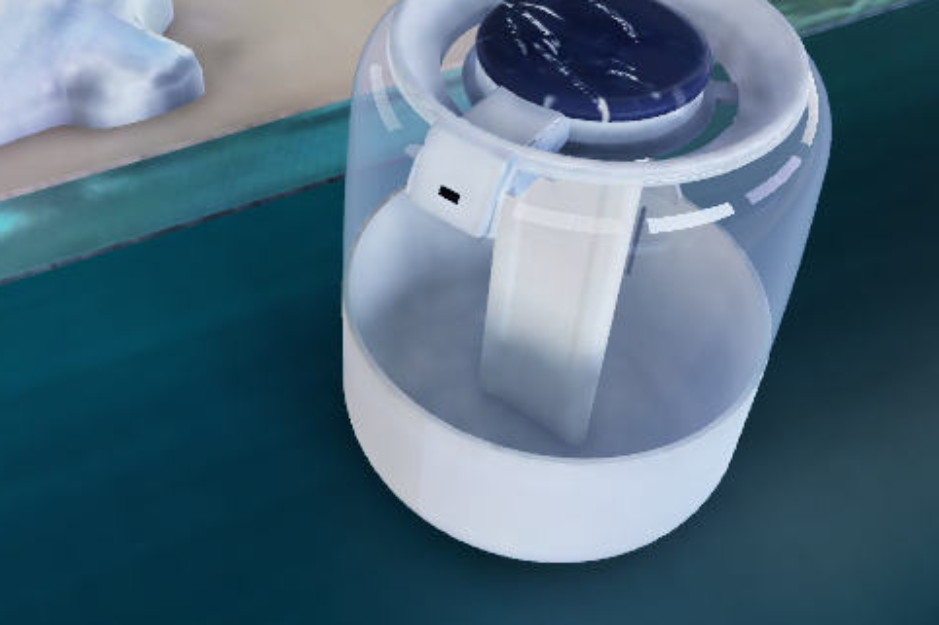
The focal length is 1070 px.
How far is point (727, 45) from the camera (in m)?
0.361
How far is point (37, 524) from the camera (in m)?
0.436
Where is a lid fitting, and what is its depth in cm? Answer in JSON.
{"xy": [581, 94], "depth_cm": 32.1}
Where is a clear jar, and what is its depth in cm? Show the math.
Pixel: (622, 431)
Opposite edges: (343, 262), (780, 321)
Span in the image = √((780 − 343)² + (321 − 262)²) = 441 px
Actual span ≈ 14.6 cm
Distance from the camera = focal length × actual span ÷ span in the image = 1070 × 14.6 ÷ 441 = 35.4 cm
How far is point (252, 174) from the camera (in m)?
0.597
